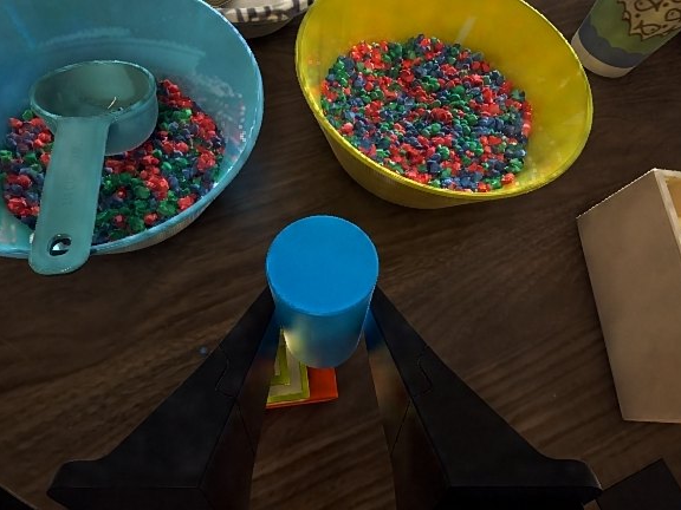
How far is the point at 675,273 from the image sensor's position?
0.216 meters

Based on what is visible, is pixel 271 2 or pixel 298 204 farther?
pixel 271 2

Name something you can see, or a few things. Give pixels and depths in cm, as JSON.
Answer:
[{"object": "yellow bowl", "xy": [552, 126], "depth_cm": 25.3}, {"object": "blue measuring cup", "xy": [73, 102], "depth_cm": 22.5}, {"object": "blue cylinder block", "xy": [333, 299], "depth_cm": 9.7}]

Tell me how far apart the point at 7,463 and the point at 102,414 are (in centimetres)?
4.4

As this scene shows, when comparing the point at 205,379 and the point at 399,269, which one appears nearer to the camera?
the point at 205,379

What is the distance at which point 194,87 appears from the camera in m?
0.251

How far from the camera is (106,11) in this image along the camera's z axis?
228mm

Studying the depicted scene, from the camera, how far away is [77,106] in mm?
228

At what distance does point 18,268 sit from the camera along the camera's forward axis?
0.213 m

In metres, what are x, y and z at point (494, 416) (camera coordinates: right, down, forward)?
(0.032, 0.033, 0.084)

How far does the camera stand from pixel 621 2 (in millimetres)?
309

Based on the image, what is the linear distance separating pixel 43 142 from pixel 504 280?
0.969 feet

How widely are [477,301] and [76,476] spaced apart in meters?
0.228

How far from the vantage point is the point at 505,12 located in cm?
27.2

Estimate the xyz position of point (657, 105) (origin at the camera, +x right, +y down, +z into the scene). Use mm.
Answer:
(268, -127, 352)

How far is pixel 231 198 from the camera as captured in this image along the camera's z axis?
9.90 inches

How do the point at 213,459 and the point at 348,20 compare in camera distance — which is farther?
the point at 348,20

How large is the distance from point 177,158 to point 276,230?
0.242 feet
